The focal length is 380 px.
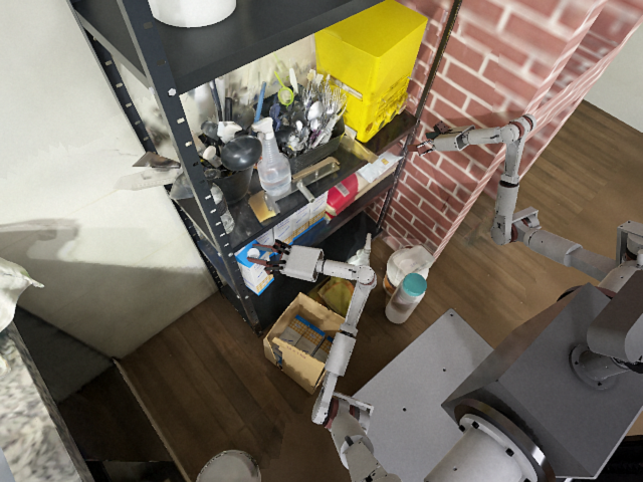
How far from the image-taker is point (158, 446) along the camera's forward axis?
1.290m

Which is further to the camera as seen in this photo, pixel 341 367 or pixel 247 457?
pixel 247 457

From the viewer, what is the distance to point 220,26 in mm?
613

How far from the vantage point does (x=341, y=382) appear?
1.563 m

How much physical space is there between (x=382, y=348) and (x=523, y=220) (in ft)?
2.657

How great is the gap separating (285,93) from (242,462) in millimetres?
1145

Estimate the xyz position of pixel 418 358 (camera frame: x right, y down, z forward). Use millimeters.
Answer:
(319, 388, 1234)

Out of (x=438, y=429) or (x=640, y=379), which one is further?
(x=438, y=429)

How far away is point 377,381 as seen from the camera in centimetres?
119.1

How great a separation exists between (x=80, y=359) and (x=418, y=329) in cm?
130.0

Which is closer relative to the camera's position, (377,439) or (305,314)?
(377,439)

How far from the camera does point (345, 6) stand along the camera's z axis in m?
0.674

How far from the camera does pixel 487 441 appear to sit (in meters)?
0.578

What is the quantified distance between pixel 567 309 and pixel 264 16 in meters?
0.714

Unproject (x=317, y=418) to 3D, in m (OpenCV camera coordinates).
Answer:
(-0.008, 0.418, 0.885)

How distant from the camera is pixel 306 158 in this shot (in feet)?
3.510

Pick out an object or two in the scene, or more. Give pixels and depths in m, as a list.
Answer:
- ladle (247,148): 0.805 m
- jar (411,289): 1.437 m
- brown cardboard box (301,371): 1.344 m

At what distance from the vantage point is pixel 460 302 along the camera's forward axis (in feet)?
5.826
